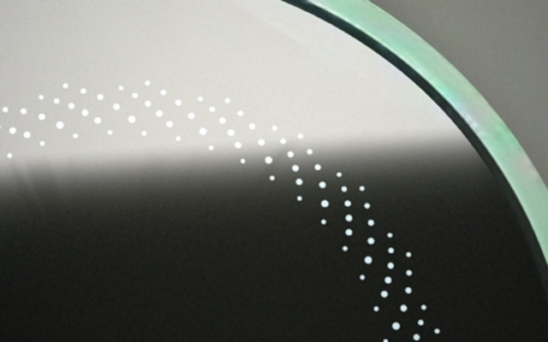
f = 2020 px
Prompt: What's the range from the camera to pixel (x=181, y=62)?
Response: around 56.9 centimetres

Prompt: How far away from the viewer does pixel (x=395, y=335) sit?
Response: around 55.6 centimetres

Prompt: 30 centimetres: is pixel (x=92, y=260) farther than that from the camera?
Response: yes

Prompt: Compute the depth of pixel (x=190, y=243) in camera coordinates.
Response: around 55.6 centimetres

